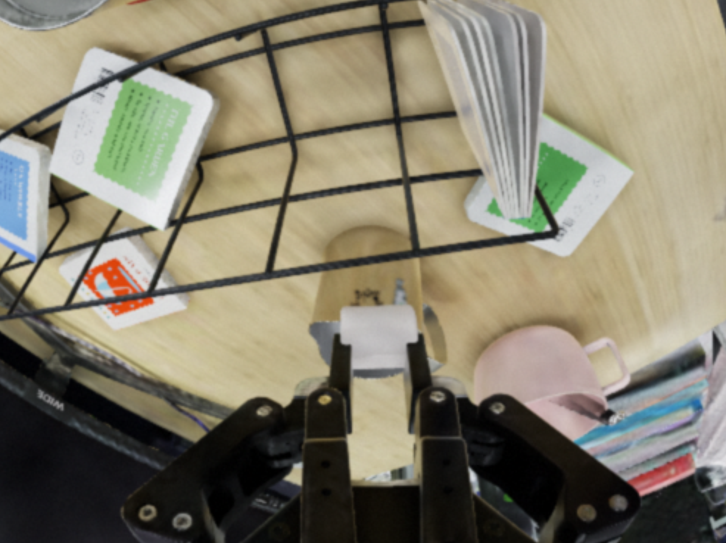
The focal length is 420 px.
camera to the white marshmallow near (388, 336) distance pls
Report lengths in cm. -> About 16 cm
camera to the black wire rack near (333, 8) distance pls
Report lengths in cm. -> About 16 cm
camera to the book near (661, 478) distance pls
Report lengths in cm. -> About 43 cm
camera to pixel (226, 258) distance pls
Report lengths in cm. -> About 32 cm
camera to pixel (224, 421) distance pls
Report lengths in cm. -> About 11 cm
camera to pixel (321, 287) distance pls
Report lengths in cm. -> About 28 cm
